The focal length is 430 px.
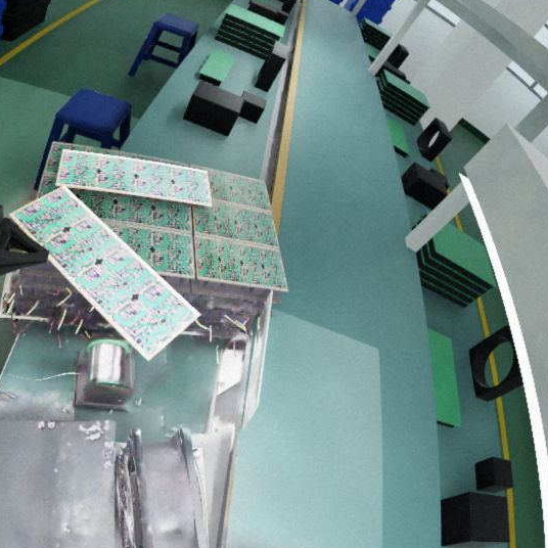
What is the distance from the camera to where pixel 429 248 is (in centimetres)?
127.4

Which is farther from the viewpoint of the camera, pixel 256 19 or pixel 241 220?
pixel 256 19

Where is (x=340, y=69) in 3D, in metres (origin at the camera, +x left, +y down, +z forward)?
(-0.334, -1.024, 1.966)

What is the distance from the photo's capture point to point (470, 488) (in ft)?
3.15

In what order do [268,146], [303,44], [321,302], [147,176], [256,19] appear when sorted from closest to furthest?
[147,176] < [321,302] < [268,146] < [256,19] < [303,44]

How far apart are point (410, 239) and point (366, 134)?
57.0 centimetres

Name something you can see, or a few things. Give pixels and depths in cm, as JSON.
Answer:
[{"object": "circuit board", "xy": [123, 301], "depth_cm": 51.9}, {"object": "grey fan", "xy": [174, 539], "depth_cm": 40.5}, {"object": "dark rectangular slab", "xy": [43, 532], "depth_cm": 46.5}]

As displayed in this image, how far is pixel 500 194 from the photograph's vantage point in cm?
24.6

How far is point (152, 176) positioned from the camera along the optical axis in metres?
0.78

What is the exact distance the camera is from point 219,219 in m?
0.83

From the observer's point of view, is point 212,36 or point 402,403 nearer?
point 402,403

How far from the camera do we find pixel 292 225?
1.04 meters

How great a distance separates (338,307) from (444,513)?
565mm

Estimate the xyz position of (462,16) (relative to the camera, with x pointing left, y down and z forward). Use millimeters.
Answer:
(-387, -543, 729)

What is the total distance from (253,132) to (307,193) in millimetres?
429

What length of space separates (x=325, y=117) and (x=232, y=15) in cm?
74.5

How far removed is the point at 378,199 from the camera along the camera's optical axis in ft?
4.31

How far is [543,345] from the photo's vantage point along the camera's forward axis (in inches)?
7.07
